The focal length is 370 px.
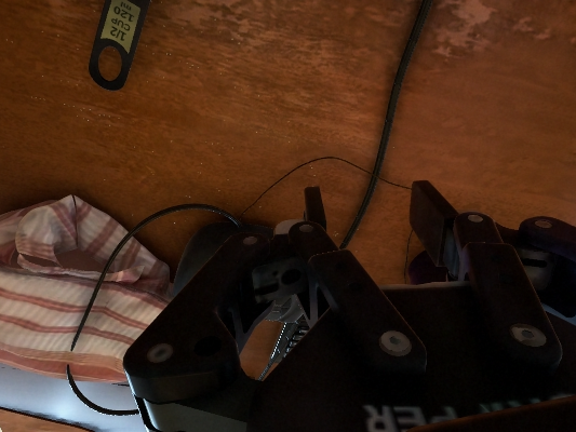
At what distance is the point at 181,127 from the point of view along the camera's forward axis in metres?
0.281

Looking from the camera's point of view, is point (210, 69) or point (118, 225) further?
point (118, 225)

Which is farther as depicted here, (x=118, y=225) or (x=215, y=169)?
(x=118, y=225)

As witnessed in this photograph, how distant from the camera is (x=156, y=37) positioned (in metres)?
0.238

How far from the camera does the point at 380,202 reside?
0.330 metres

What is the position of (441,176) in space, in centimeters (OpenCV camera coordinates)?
(12.8, -3.3, 31.0)

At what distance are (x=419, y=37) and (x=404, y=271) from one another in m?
0.231

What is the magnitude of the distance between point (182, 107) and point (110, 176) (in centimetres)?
9.4

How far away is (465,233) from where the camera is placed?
0.114m

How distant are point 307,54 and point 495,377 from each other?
0.223 meters

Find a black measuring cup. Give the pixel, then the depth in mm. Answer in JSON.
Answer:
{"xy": [120, 24], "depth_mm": 199}

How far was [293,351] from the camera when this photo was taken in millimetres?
81

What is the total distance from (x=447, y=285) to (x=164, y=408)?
0.074 meters

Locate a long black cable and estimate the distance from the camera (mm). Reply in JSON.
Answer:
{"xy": [379, 160], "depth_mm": 294}

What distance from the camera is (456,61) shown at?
0.809 ft

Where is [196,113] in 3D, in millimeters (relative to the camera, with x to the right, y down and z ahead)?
(-67, -75, 273)

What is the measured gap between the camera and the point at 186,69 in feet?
0.825

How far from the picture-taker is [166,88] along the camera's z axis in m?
0.260

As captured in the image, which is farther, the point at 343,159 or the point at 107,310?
the point at 107,310
